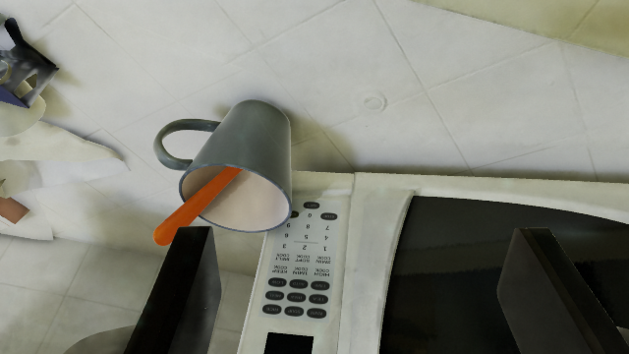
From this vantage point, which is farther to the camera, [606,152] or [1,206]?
[1,206]

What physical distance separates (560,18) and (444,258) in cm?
20.6

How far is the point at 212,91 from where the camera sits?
17.36 inches

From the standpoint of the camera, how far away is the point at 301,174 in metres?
0.472

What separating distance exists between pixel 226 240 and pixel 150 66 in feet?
0.984

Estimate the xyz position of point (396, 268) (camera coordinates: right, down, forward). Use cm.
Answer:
(7.0, 7.8, 39.0)

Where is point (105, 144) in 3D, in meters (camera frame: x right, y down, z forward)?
(-0.239, -0.038, 0.523)

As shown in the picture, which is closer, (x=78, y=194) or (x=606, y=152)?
(x=606, y=152)

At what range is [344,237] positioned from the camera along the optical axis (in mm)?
417

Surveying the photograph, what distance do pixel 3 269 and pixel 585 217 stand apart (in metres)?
0.748

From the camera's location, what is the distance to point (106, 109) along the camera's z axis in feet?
1.572

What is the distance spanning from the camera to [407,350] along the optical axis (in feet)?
1.133

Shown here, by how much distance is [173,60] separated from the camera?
1.371 ft

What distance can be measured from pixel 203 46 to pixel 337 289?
24.0 centimetres

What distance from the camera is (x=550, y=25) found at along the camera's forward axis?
1.121 feet

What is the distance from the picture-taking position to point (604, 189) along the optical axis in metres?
0.426

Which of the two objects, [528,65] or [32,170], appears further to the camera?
[32,170]
